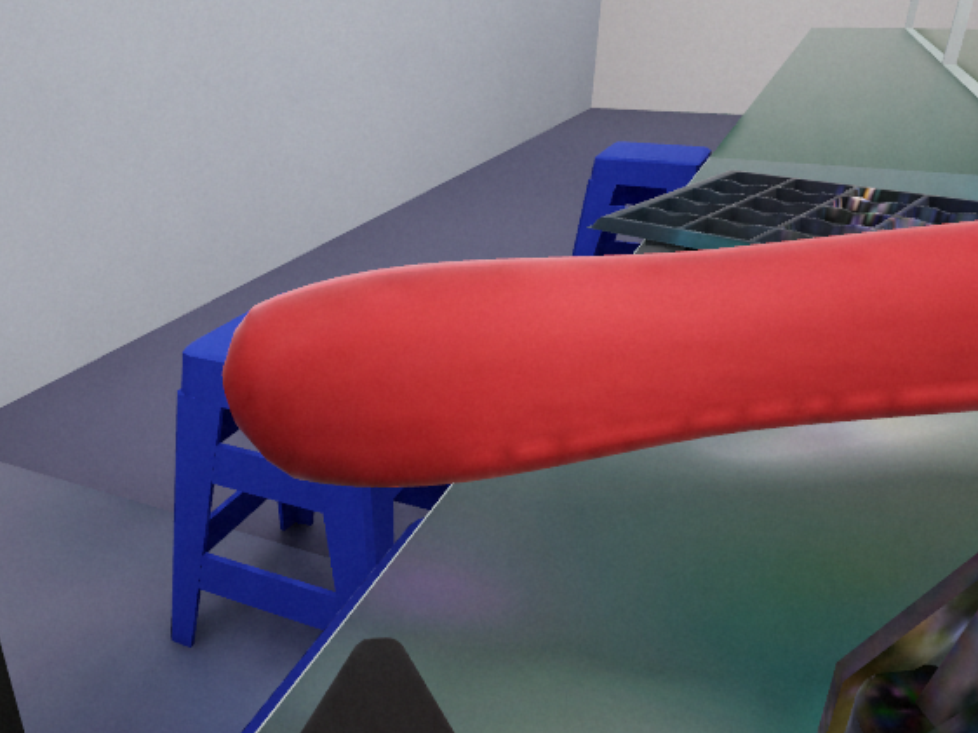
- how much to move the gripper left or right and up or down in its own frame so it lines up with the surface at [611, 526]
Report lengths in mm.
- Right: 96mm, then down: 123mm
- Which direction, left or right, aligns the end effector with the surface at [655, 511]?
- Right
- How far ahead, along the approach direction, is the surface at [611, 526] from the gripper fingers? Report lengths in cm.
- Approx. 23.6cm
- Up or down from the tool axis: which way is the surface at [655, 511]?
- Down
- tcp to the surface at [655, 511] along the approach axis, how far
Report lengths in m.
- Approx. 0.247m
